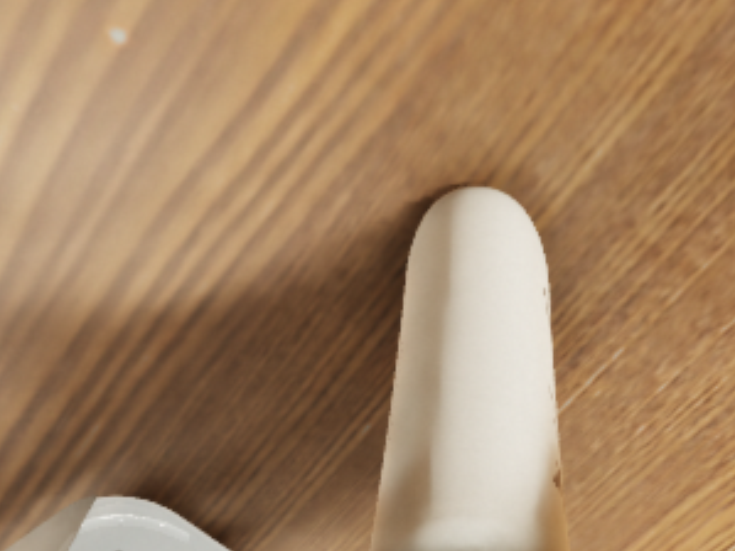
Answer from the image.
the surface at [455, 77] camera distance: 0.190m.
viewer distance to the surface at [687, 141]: 0.192m.
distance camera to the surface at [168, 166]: 0.208m.
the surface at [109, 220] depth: 0.217m.
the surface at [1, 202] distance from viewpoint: 0.217m.
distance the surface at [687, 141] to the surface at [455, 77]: 0.046m.
